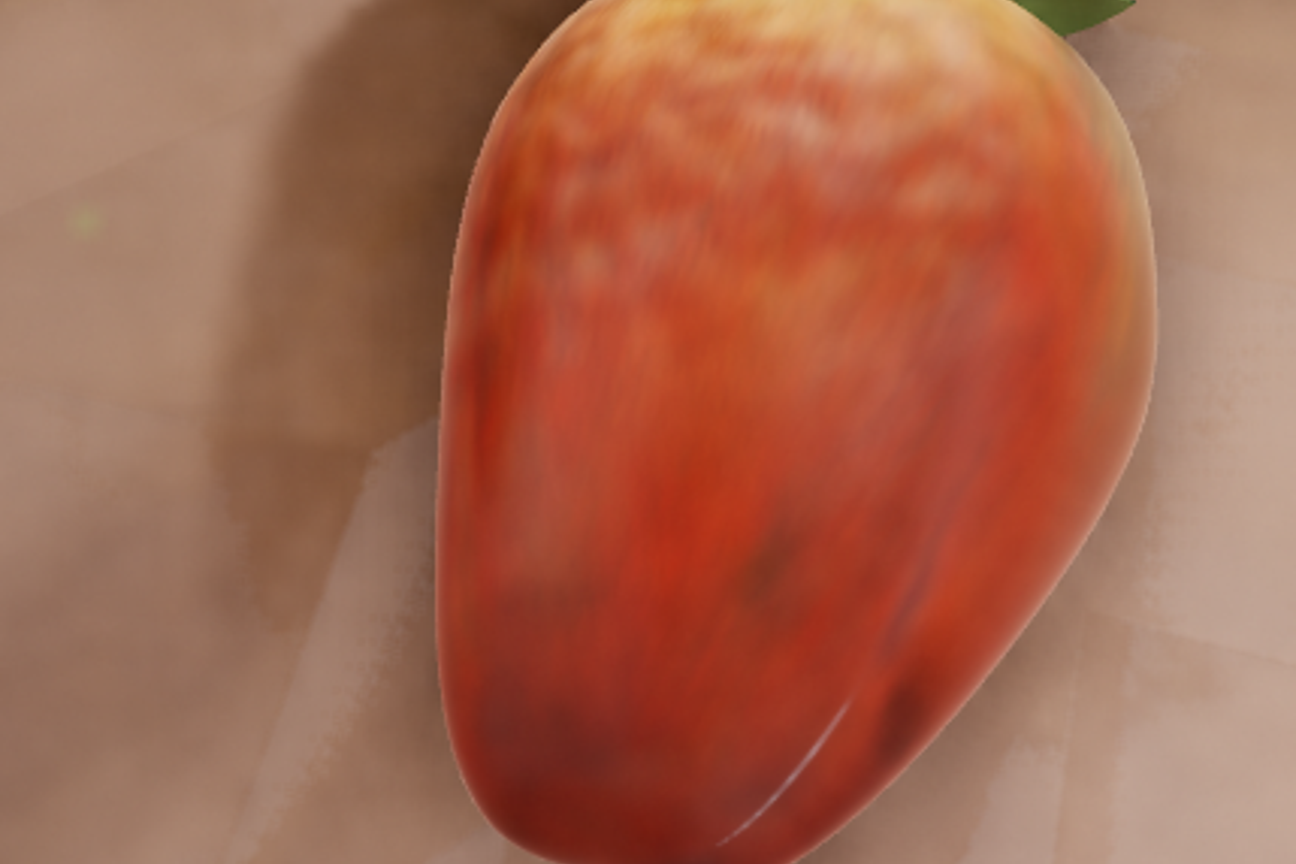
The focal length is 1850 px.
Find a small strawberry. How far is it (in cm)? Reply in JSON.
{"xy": [696, 306], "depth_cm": 11.9}
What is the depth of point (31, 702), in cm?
14.2
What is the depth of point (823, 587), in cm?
11.4
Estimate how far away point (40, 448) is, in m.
0.149
